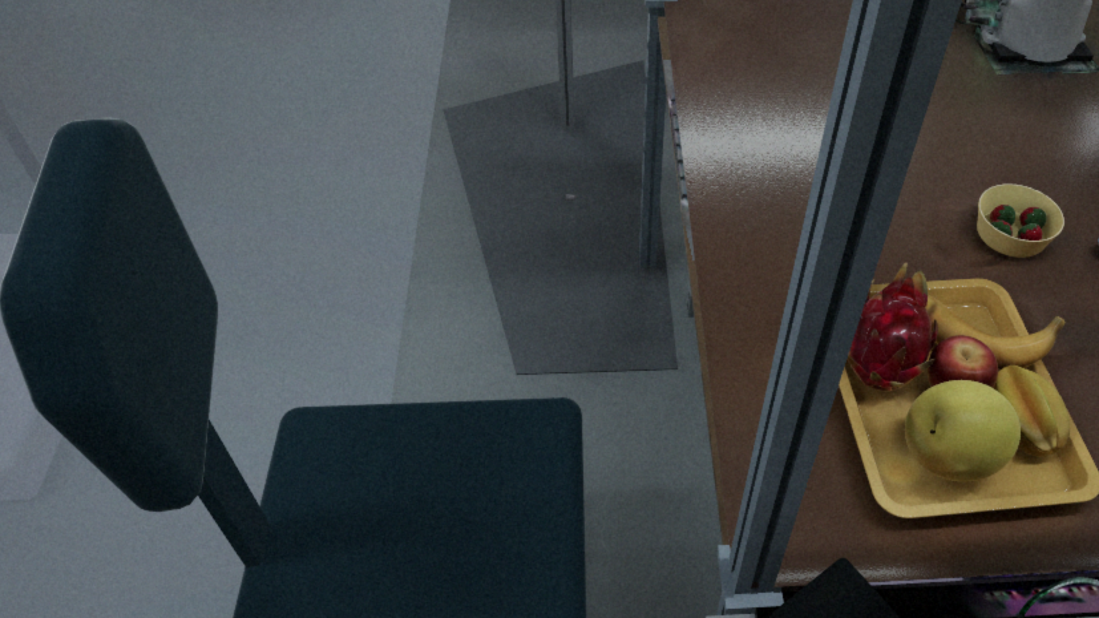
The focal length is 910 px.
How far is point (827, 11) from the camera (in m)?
1.703
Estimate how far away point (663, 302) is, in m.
2.189
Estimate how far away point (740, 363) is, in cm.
113.6
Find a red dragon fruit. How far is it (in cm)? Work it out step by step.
Position in the image: (896, 323)
Edges: (880, 390), (918, 271)
Span in the image = sqrt((918 - 880)^2 + (390 - 271)^2) = 125 px
Actual span ≈ 15.5 cm
Depth = focal length * actual span / span in the image = 910 * 15.5 / 125 = 112.8 cm
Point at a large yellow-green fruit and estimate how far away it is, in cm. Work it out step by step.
Position in the image: (965, 427)
Edges: (904, 430), (1020, 430)
Span in the image = 1020 - 904 = 116 px
Actual span ≈ 12.1 cm
Depth = focal length * actual span / span in the image = 910 * 12.1 / 116 = 94.9 cm
